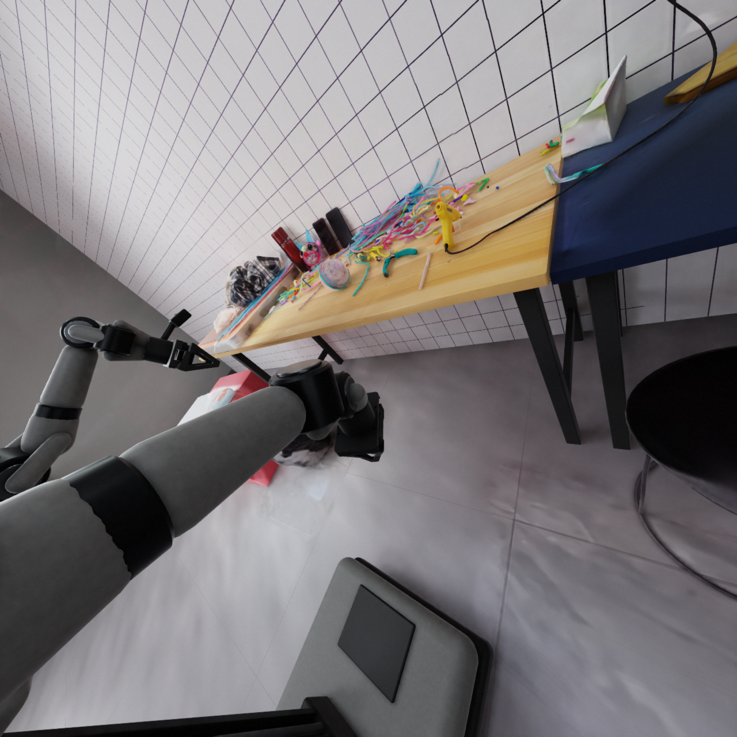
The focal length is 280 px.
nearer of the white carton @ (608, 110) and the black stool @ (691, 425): the black stool
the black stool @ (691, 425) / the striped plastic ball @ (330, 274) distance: 88.7 cm
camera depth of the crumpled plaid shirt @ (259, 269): 142.8 cm
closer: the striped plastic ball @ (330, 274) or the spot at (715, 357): the spot at (715, 357)
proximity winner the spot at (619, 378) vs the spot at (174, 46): the spot at (619, 378)
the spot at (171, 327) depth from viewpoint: 65.5 cm
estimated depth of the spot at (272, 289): 140.6 cm
